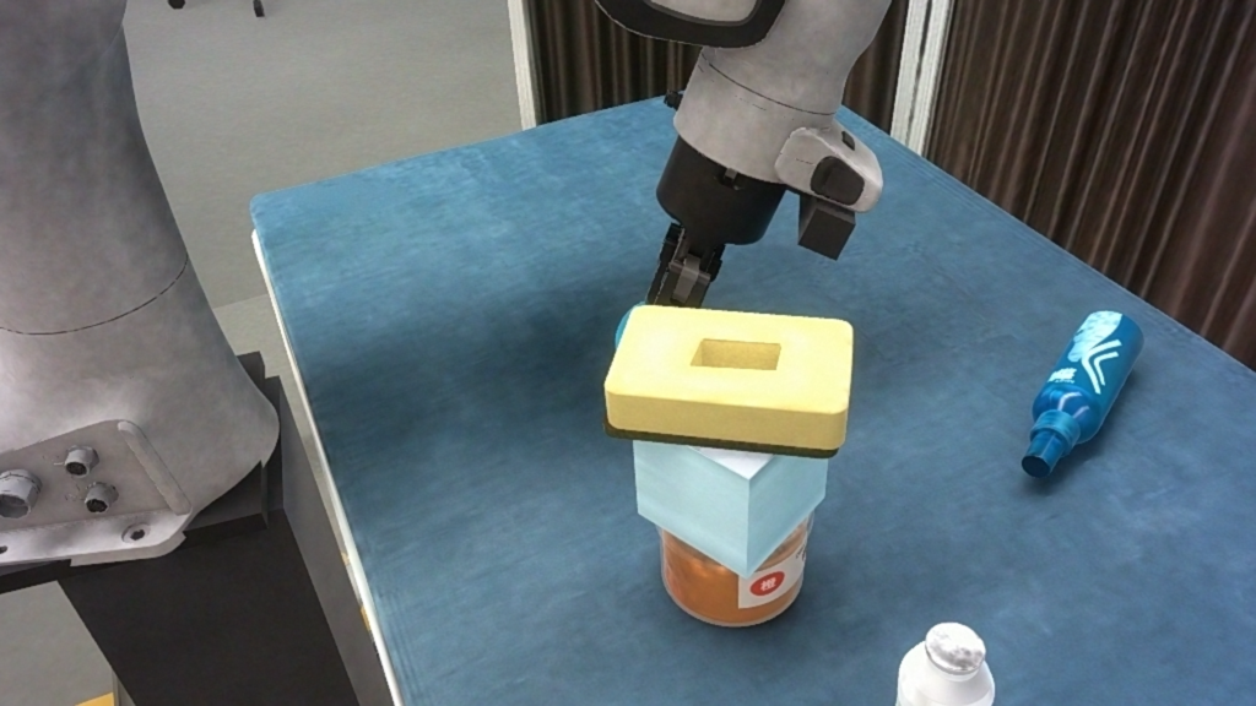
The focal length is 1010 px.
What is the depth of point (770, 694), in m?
0.512
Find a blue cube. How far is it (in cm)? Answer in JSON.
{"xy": [764, 490], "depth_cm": 46.3}
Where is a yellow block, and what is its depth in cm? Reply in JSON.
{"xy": [653, 375], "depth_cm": 46.1}
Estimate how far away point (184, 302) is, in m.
0.585
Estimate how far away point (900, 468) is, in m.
0.631
